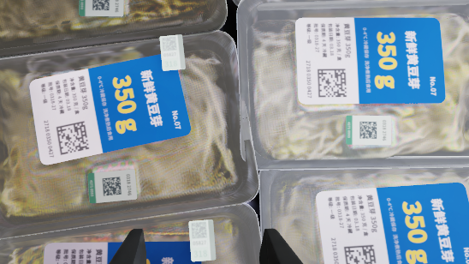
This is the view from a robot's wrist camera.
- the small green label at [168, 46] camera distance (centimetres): 24
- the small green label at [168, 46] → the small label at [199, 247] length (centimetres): 14
